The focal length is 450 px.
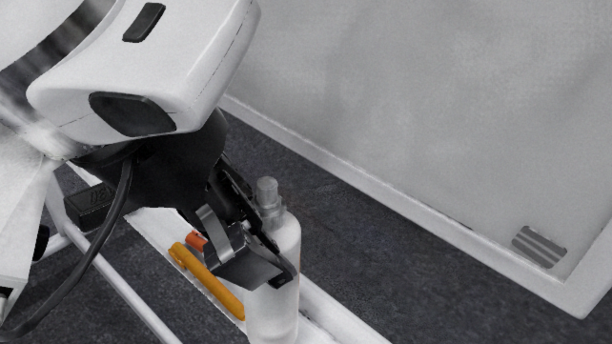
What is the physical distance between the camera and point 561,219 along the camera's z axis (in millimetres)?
251

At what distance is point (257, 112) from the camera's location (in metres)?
0.39

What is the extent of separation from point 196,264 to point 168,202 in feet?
1.03

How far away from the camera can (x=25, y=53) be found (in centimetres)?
15.6

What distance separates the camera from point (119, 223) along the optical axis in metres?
1.63

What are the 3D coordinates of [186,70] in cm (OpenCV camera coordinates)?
(-4.1, -3.4, 15.2)

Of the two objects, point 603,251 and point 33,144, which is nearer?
point 33,144

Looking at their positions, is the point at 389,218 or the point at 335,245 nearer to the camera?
the point at 335,245

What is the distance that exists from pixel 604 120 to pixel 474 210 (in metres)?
0.09

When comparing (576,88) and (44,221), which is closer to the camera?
(576,88)

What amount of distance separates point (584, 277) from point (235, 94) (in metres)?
0.29

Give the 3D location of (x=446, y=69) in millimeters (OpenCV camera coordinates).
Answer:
(77, -56, 259)

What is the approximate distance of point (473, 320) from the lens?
1.40m

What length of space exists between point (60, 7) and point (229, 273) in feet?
0.47

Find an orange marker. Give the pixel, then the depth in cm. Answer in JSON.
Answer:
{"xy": [204, 273], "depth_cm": 51.2}

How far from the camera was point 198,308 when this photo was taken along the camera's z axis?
53.82 inches

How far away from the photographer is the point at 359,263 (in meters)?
1.55

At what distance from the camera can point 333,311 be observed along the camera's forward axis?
0.47 metres
